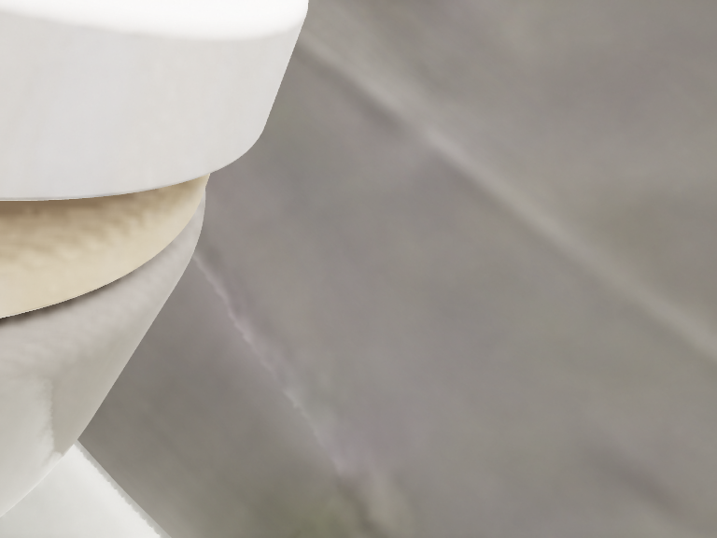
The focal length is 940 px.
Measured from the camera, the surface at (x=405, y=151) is 0.604 m away.
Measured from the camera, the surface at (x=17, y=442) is 0.220 m away.
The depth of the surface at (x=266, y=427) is 0.648 m.
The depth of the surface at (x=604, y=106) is 0.575 m.
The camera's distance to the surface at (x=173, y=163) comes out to 0.188 m.
